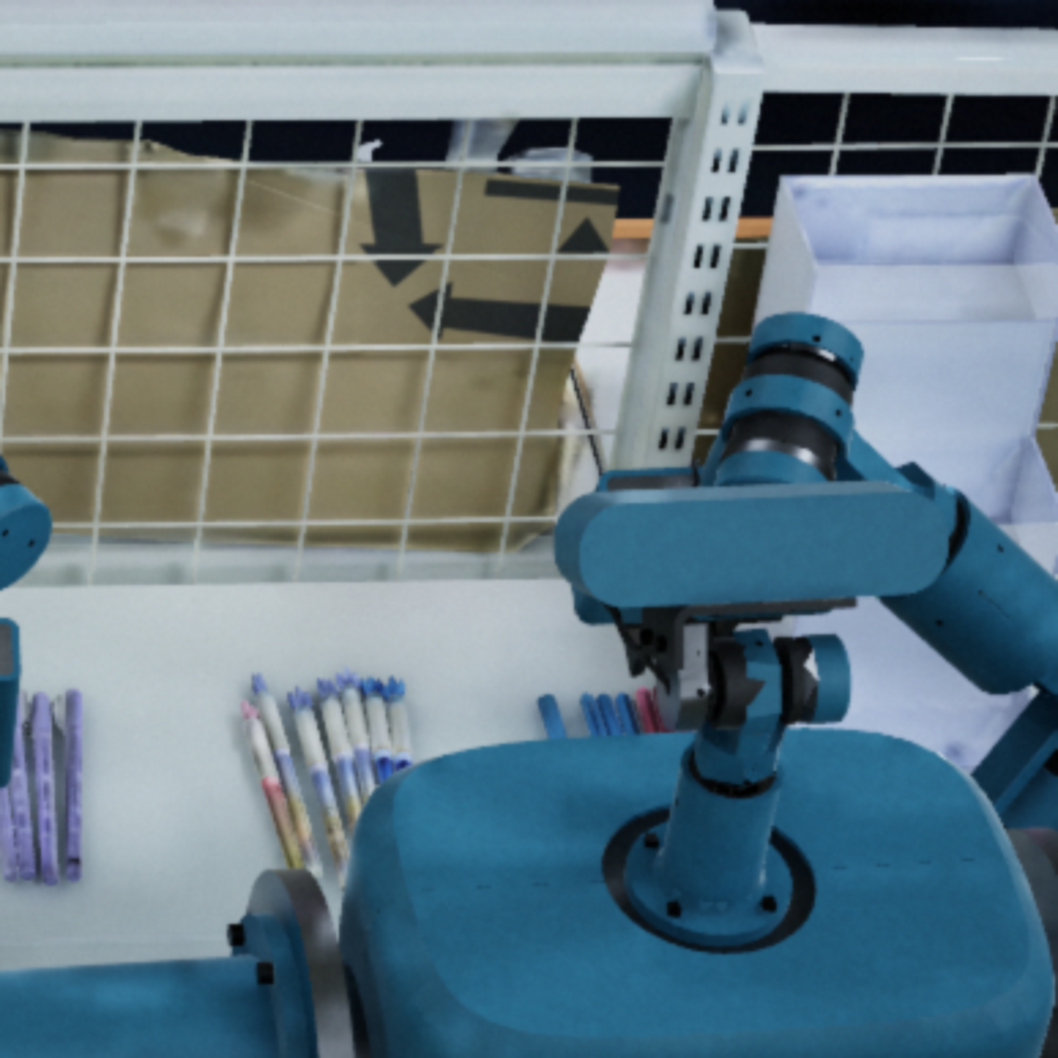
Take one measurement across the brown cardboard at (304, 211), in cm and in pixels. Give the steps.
Actual span ~ 5.9 cm
Edges: (241, 211), (344, 211)
Span in the image = 344 - 241 = 103 px
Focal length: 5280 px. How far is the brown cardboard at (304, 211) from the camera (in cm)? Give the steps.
Distance from the camera = focal length * actual span / span in the image = 5280 * 5.9 / 103 = 302.4 cm
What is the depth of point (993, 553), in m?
2.621
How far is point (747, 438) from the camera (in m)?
2.547
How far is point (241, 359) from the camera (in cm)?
303.2
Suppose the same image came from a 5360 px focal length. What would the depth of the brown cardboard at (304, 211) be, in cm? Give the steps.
Distance from the camera = focal length * actual span / span in the image = 5360 * 5.9 / 103 = 307.0 cm
